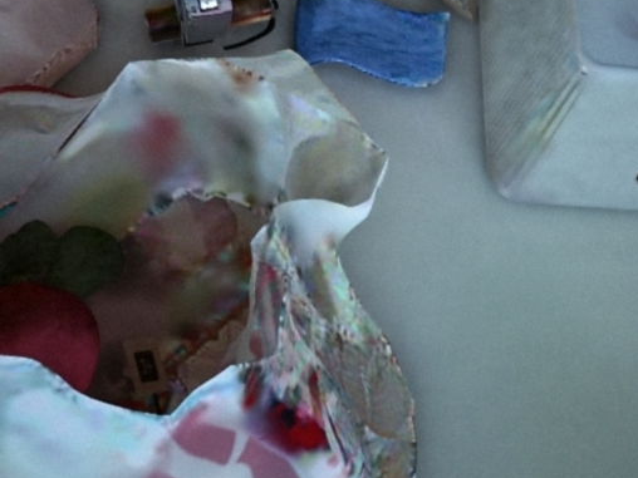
> is the blue kitchen sponge @ (339, 10) thinner than 120 millimetres across
Return JSON.
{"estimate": true}
> Please, the length of the blue kitchen sponge @ (339, 10)? Give it in millimetres. Return JSON.
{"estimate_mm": 116}
> How far is the small bronze torch @ (259, 4) away from the blue kitchen sponge @ (339, 10)? Give it in millimetres. Return JSON.
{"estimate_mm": 59}
